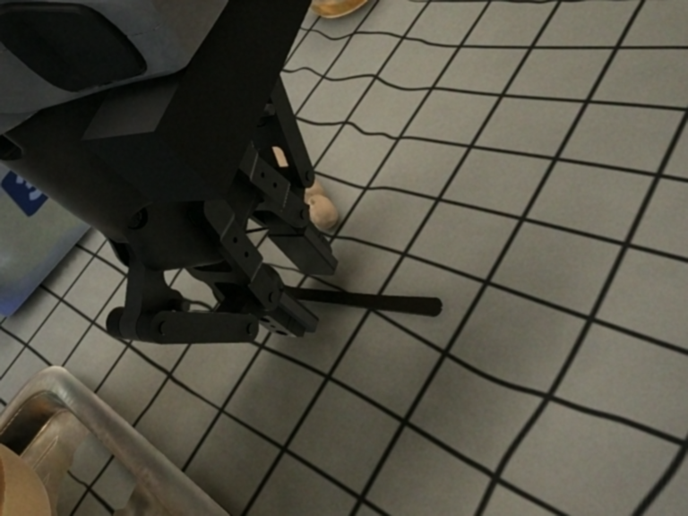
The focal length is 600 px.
As seen in the photo, which lies farther from the camera: the black spoon near 377,304 or the spot at 466,427?
Options: the black spoon near 377,304 | the spot at 466,427
the black spoon near 377,304
As seen in the photo, which lies farther from the camera: the spot at 399,202 or the spot at 653,159?
Options: the spot at 653,159 | the spot at 399,202
the spot at 399,202
Figure out the depth difference between the spot at 353,301 and the closer spot at 633,378
Options: 7.7 centimetres | 14.1 centimetres
7.7 centimetres
Give the depth of the spot at 82,310 relative to the camera.
Options: 41.1 centimetres | 26.8 centimetres
41.1 centimetres
Work out how far the spot at 612,425 is from the camera's viewpoint.
Options: 12.9 centimetres | 22.5 centimetres
22.5 centimetres
How far does the spot at 633,378 sit from the spot at 353,301?
Options: 6.3 centimetres | 2.9 centimetres | 13.4 centimetres | 28.6 centimetres
13.4 centimetres
What is the true 3D distance from the black spoon near 377,304 to the spot at 82,310?
Options: 22.6 centimetres | 48.5 centimetres
22.6 centimetres
